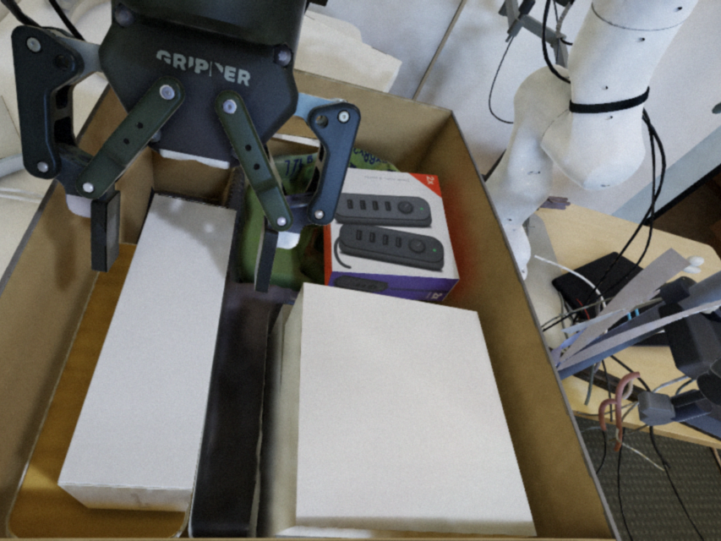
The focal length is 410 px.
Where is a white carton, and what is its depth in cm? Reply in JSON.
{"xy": [148, 442], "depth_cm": 18.2}
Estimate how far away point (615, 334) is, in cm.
61.9
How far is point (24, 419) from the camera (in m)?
0.24
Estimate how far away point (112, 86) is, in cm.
16.9
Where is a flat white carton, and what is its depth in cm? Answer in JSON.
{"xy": [360, 443], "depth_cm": 23.0}
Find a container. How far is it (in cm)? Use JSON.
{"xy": [7, 520], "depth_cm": 21.4}
